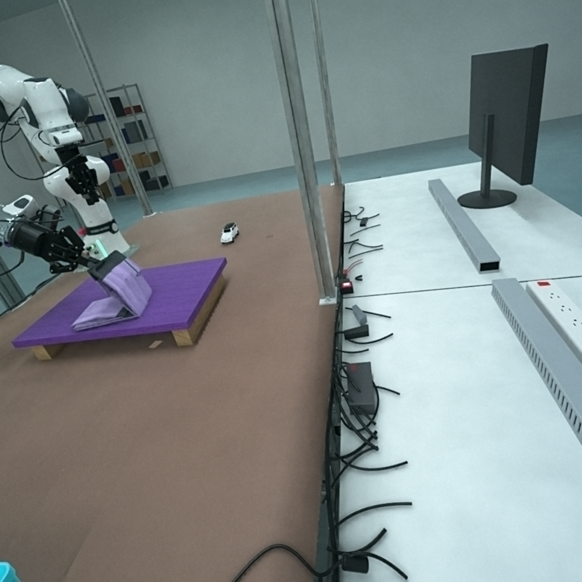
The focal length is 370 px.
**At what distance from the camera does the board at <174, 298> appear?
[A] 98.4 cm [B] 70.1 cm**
A

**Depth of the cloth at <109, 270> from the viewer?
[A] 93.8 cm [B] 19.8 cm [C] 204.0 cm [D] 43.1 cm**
A

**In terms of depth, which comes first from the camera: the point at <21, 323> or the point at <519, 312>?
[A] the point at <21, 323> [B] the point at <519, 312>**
B

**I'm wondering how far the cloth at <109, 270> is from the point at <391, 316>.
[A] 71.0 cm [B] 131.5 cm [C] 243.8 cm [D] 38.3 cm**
A

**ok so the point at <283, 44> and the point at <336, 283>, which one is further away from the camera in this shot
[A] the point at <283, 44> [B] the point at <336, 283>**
B

